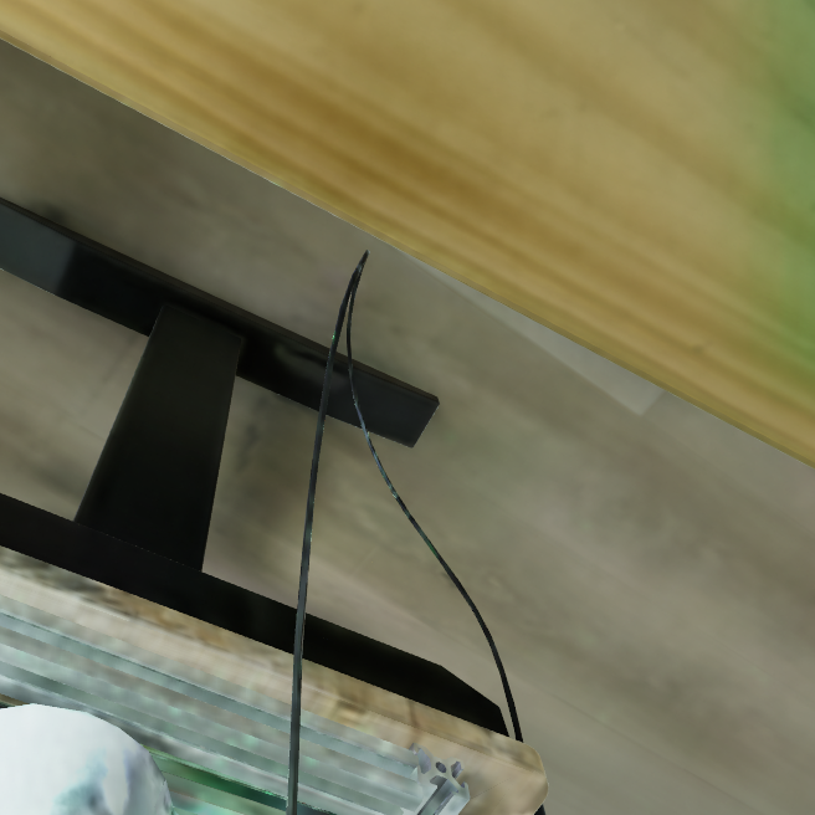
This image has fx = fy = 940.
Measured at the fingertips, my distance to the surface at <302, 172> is 130 mm.
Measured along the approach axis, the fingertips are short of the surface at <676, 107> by 130 mm.
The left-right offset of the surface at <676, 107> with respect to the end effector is 70 mm to the right.
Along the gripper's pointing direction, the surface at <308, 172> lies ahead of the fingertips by 129 mm.
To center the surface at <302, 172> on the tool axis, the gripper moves 10 mm to the left and 13 mm up.
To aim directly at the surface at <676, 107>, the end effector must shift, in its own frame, up.
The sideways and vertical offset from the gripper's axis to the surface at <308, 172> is 8 mm to the left and 13 mm up.
